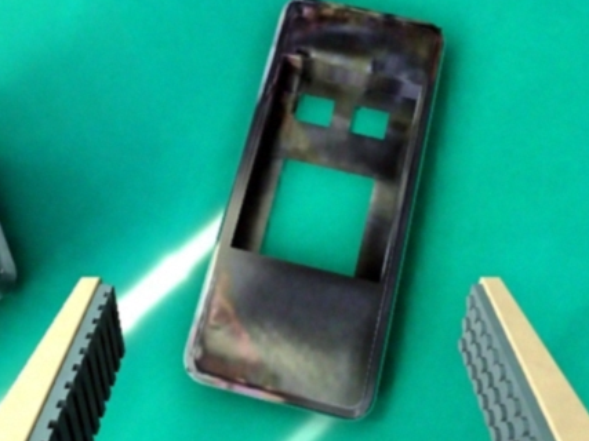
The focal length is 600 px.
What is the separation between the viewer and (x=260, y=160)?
19.7 centimetres

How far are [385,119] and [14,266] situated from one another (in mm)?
129

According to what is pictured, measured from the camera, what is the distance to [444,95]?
0.672ft

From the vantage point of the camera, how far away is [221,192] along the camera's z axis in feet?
0.642

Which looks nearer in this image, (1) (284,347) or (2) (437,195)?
(1) (284,347)

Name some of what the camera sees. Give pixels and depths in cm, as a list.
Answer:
- dark rectangular housing (316,346): 17.1 cm

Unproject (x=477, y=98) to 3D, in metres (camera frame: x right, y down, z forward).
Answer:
(0.063, -0.042, 0.205)

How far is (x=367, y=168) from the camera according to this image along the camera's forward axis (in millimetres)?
196

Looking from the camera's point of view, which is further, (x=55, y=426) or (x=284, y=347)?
(x=284, y=347)

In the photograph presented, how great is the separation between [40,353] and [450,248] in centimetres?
12.8

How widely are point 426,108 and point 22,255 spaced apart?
0.137 meters

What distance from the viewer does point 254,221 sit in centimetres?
19.2

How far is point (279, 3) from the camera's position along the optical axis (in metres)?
0.213

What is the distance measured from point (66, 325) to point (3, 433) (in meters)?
0.025

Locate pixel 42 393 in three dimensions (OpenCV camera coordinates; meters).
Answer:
(-0.042, 0.029, 0.100)

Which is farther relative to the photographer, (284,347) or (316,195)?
(316,195)

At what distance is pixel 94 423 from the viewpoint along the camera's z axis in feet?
0.379

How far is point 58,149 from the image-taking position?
0.653ft
